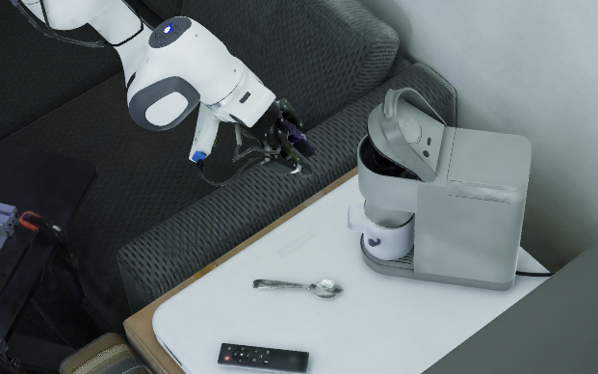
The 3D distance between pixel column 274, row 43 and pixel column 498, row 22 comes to 0.52 m.
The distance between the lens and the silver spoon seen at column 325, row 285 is 2.20 m.
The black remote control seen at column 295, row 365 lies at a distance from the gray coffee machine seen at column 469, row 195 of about 0.41 m.
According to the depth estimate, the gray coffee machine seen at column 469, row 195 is 1.98 m from the camera.
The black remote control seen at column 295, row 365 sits 2.09 m from the camera.
